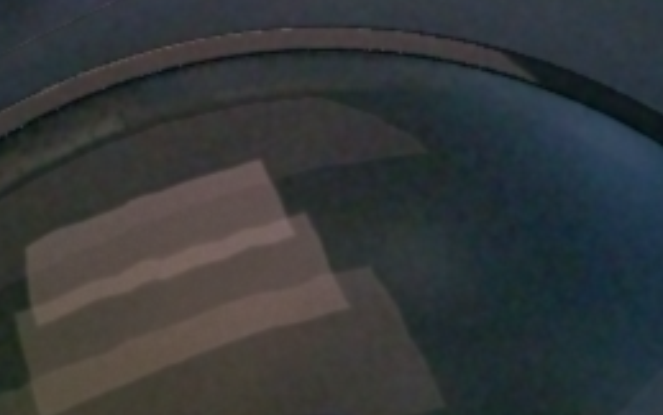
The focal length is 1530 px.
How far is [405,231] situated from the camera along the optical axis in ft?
0.449

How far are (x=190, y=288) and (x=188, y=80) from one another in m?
0.023

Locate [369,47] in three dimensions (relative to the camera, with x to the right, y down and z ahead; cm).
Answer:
(0.4, -1.6, 15.2)

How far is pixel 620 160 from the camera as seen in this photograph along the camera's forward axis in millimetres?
143

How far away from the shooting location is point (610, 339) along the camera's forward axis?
0.134 m

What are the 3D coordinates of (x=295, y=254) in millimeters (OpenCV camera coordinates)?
(-3, 4, 136)

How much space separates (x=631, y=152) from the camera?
144 mm

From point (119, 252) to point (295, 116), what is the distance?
0.069 feet

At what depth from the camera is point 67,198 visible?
140 millimetres

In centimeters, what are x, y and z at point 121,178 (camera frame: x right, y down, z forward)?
(-1.9, -0.3, 14.0)

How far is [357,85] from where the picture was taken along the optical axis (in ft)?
0.475

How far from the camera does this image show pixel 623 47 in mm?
155

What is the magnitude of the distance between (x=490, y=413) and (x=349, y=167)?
1.03 inches

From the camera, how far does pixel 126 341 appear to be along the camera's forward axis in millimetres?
133

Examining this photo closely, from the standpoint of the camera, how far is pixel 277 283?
13.4 cm
